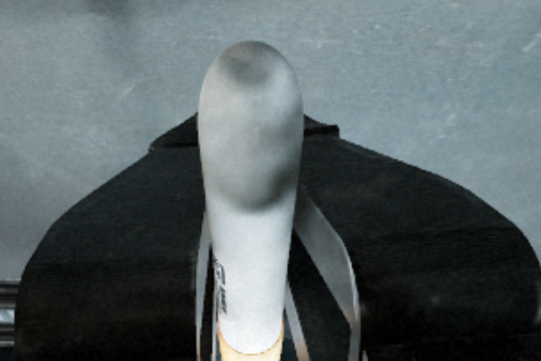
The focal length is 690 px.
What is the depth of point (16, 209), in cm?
41.7
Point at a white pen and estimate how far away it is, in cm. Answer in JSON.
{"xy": [240, 124], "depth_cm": 6.5}
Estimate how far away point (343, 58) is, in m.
0.263
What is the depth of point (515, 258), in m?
0.074
